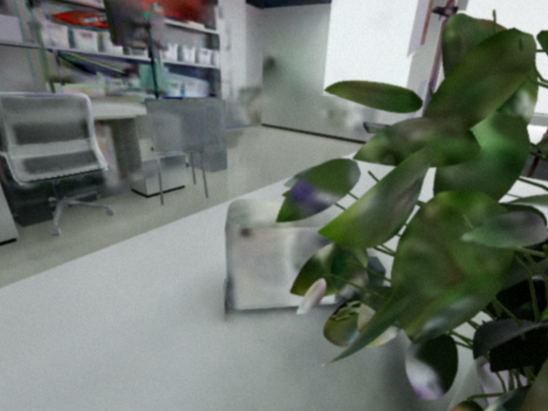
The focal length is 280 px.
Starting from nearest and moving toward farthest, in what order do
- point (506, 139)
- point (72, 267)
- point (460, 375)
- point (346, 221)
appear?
point (346, 221) → point (506, 139) → point (460, 375) → point (72, 267)

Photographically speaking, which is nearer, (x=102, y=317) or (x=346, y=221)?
(x=346, y=221)

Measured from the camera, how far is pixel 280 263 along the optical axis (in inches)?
14.37

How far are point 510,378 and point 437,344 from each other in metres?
0.05

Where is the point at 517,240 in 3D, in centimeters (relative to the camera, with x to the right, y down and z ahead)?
(7.5, 1.1, 7.9)

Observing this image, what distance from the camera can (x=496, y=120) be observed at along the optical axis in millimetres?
134

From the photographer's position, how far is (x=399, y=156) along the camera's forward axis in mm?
136

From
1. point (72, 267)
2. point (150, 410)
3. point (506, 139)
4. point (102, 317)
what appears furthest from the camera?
point (72, 267)

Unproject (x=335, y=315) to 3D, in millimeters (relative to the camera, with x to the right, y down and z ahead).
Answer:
(48, 84, 211)

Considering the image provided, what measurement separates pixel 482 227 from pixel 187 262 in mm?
484

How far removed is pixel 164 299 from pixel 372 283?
29.8cm

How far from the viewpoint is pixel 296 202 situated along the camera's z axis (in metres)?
0.17

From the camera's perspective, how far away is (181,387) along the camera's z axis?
30.5 centimetres

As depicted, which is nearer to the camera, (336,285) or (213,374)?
(336,285)

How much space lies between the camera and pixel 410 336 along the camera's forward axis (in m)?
0.15

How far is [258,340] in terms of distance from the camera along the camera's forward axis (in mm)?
358

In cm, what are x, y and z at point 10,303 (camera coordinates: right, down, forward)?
(-34.8, 13.2, 41.7)

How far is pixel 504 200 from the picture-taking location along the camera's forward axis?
853 mm

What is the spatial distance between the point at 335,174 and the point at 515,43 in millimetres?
106

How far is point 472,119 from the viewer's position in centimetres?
13.2

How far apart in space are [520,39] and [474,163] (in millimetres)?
60

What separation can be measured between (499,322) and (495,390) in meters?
0.12
